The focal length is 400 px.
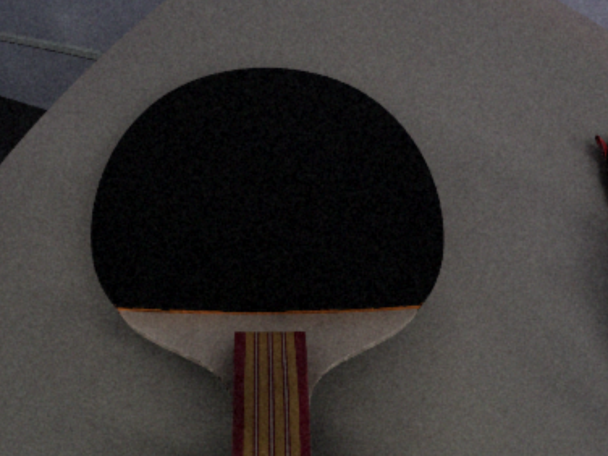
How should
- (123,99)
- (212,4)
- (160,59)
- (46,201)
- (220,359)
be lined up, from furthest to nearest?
(212,4) → (160,59) → (123,99) → (46,201) → (220,359)

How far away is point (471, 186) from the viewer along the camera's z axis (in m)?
0.223

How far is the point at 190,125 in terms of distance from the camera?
0.181 m

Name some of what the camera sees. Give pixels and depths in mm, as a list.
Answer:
- table tennis paddle (243, 232): 148 mm

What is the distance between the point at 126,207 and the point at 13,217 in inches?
2.67

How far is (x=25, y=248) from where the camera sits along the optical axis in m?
0.151

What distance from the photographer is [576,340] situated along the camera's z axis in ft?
0.595

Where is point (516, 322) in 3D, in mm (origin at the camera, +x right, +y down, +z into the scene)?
(107, 48, 181)

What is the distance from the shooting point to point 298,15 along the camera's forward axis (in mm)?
292

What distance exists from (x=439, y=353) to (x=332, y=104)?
0.130 metres

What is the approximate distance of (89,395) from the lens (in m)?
0.128

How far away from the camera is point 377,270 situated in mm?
142

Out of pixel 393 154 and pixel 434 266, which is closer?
pixel 434 266

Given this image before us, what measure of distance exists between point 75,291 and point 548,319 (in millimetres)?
230

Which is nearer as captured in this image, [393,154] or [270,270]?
[270,270]

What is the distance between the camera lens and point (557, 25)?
44.2 cm

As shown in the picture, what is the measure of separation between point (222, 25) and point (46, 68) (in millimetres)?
1091

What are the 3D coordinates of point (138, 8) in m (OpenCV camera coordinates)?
(-0.373, -0.506, 0.775)
